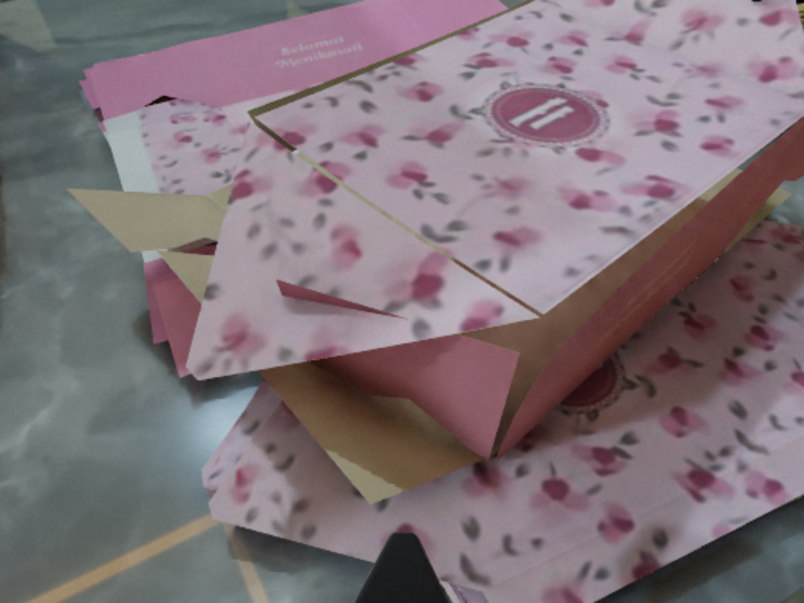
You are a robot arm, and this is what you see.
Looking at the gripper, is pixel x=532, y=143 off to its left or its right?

Right.

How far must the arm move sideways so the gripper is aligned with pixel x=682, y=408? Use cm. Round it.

10 cm to the right.

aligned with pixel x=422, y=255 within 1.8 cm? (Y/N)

N.

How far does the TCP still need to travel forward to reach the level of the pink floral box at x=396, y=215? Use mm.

78 mm.

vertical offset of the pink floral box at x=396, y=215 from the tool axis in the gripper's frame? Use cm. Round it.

4 cm up.

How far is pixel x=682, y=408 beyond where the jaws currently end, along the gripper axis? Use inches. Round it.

4 in.

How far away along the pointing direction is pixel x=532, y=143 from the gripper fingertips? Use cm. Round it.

11 cm.

